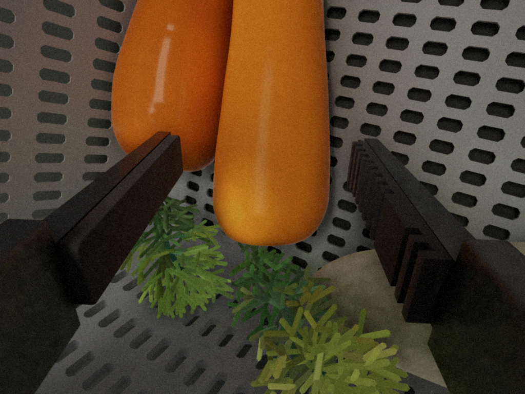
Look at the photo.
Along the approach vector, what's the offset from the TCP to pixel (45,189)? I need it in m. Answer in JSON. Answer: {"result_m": 0.016}
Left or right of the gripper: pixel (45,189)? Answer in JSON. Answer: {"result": "left"}
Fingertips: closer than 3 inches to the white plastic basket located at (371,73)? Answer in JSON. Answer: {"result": true}
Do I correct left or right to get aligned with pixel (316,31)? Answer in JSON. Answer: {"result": "right"}
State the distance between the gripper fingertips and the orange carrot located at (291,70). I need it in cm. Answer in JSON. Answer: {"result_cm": 2.7}
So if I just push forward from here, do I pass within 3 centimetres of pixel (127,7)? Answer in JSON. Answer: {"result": false}
